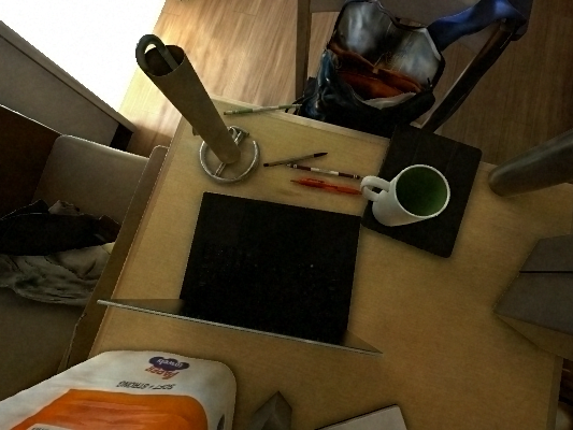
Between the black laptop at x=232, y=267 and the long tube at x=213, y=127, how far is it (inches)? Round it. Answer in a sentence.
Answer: The vector from the long tube at x=213, y=127 to the black laptop at x=232, y=267 has a length of 11 in.
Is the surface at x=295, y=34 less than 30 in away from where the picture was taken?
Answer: Nope.
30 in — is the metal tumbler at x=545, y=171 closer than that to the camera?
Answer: Yep.
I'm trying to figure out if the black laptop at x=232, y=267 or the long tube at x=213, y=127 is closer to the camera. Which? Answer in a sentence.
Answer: Of the black laptop at x=232, y=267 and the long tube at x=213, y=127, the camera is closer to the long tube.
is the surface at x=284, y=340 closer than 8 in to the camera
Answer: Nope.
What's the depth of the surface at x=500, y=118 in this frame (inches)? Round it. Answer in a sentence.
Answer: The distance between the lens and the surface at x=500, y=118 is 53 in.
